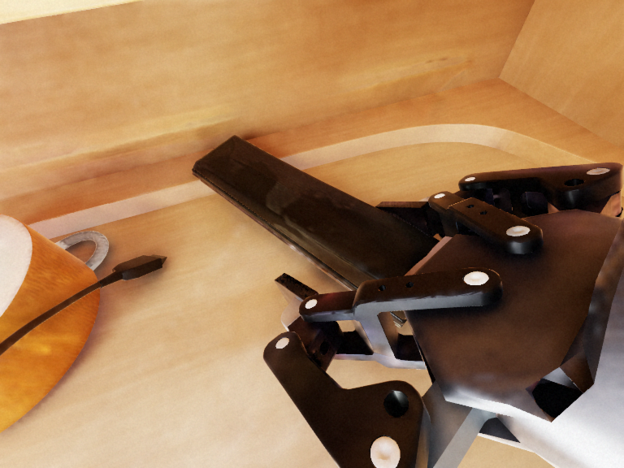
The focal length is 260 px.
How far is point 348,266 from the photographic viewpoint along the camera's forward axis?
0.490 feet

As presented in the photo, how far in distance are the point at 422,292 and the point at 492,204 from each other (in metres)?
0.098

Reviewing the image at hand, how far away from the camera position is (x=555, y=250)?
7.9cm

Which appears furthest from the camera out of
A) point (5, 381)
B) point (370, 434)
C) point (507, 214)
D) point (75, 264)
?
point (75, 264)

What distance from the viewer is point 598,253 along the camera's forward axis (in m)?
0.072

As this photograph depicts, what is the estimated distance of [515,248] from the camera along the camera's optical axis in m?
0.082

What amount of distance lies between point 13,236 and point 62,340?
0.206 ft

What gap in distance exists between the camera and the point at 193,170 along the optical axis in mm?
211

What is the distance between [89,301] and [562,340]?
0.711 feet

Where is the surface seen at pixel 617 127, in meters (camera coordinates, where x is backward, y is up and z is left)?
(-0.200, 0.080, -0.231)

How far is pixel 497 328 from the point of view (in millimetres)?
66

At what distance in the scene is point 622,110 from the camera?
195mm

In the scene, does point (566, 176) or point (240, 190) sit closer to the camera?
point (566, 176)

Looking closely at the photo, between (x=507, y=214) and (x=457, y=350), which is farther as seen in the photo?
(x=507, y=214)

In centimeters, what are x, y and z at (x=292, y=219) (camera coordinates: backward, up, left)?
(-16.6, 0.9, 1.2)

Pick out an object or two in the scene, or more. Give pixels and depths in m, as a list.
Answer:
- black keyboard cable (140, 264): 0.169 m

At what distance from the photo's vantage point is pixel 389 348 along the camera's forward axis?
0.093 metres

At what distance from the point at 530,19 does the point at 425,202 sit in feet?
0.771
